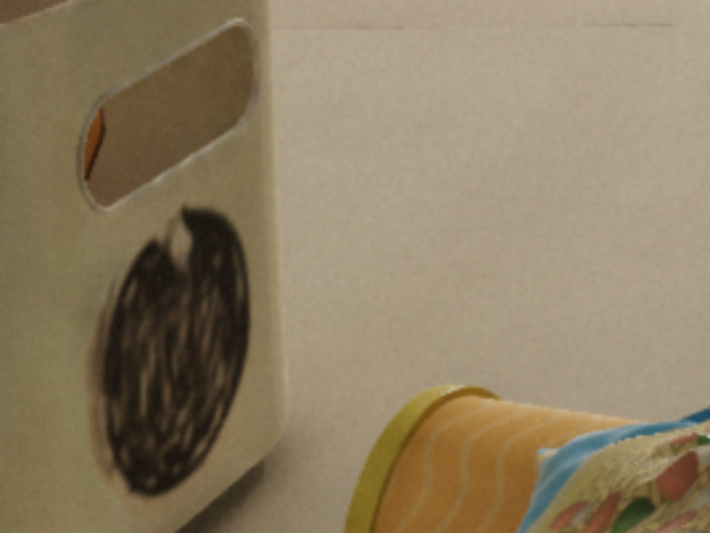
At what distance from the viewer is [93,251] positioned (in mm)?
627

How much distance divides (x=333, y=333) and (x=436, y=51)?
0.28 m

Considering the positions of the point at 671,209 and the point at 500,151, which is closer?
the point at 671,209

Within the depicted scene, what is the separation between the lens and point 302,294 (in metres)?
0.84

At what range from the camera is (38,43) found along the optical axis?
1.964ft

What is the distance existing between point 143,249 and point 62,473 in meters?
0.05

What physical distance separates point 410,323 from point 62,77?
0.22 meters

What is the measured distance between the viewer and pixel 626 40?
1.06 m

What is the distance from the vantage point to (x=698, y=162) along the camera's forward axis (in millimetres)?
916

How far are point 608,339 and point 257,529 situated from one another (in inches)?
5.39

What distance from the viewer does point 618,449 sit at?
1.463 feet

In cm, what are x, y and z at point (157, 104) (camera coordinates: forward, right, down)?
(75.1, -5.2, -4.2)

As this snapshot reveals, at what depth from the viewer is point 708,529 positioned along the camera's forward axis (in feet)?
1.30

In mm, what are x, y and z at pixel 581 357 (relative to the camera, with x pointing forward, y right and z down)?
(771, 61, 24)

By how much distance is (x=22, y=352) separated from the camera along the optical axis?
61.9 centimetres

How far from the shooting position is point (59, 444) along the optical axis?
2.073 feet

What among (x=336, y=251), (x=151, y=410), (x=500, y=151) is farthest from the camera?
(x=500, y=151)

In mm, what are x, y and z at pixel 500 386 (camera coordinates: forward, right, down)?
(758, 38, 32)

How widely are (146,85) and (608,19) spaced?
37.3 centimetres

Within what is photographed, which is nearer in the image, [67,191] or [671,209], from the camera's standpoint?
[67,191]

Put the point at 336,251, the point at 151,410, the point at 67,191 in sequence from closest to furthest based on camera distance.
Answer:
1. the point at 67,191
2. the point at 151,410
3. the point at 336,251

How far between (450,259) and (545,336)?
74mm

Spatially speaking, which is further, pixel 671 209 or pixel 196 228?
pixel 671 209
